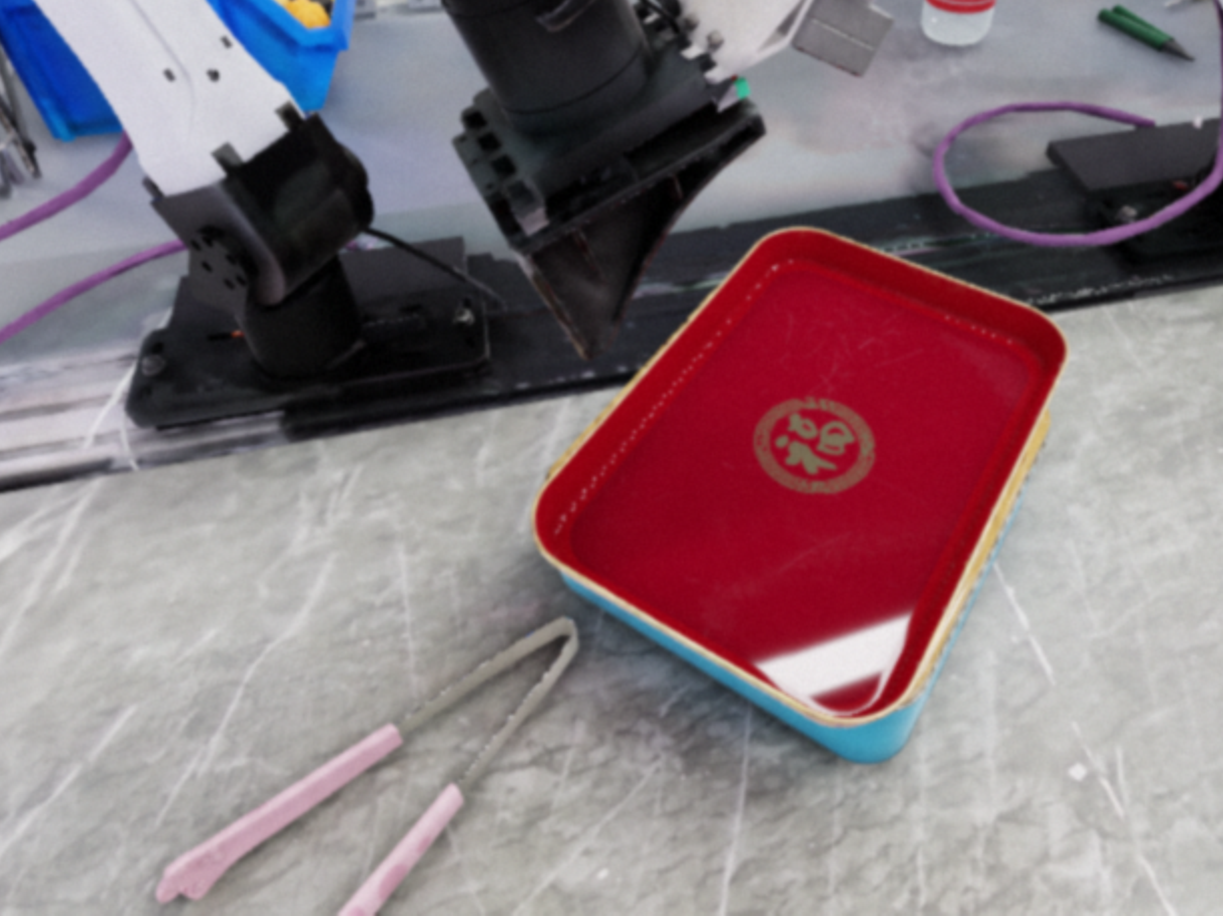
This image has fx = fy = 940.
> How wide is the dark red tray from the gripper's point of view?
16.8 cm
> Estimate depth: the dark red tray.
40.4 cm
